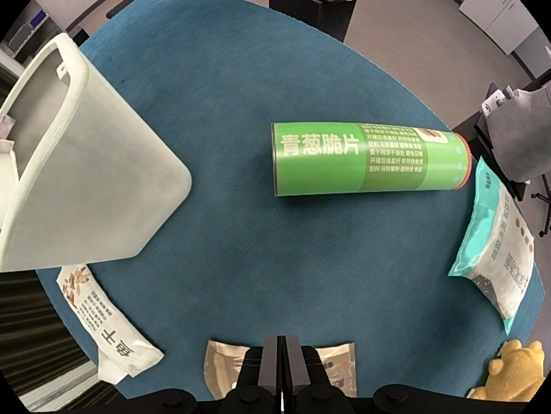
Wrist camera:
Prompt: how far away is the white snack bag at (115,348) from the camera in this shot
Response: Its depth is about 176 mm.

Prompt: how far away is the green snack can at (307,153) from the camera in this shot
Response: Its depth is about 162 mm.

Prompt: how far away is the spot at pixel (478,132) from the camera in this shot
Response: Its depth is about 238 mm.

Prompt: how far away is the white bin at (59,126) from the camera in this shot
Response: Its depth is about 55 mm.

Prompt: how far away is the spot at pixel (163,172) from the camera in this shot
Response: Its depth is about 157 mm.

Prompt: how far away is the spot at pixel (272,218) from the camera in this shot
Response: Its depth is about 219 mm.

